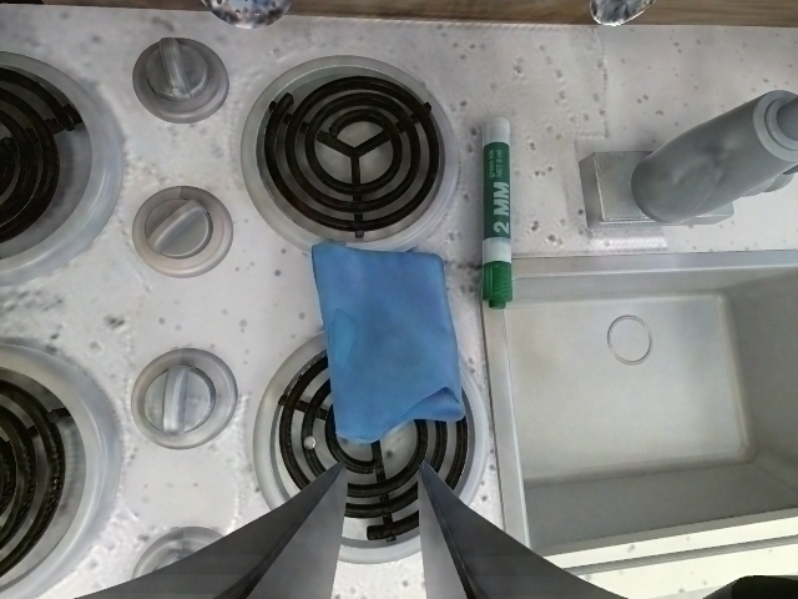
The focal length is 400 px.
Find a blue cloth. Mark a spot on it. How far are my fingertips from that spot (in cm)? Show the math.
Where the fingertips would meet: at (382, 473), depth: about 11.9 cm
Blue cloth: at (387, 295), depth: about 22.8 cm
Ahead = object depth - fingertip depth = 22.8 - 11.9 = 10.9 cm
Right of the fingertips: about -0.2 cm
Down from the fingertips: about -5.4 cm
Distance = sqrt(ahead^2 + right^2 + down^2) = sqrt(10.9^2 + (-0.2)^2 + (-5.4)^2) = 12.2 cm
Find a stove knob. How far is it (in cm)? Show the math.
Pixel: (181, 238)
Edge pixels: (178, 198), (178, 259)
Span in pixels = 259 - 198 = 61 px
Actual span: about 3.5 cm
Depth = focal length * actual span / span in pixels = 400 * 3.5 / 61 = 23.0 cm
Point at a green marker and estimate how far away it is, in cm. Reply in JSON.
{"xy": [498, 231], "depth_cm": 24.1}
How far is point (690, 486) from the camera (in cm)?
30.2
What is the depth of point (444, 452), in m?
0.22
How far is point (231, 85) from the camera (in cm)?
25.2
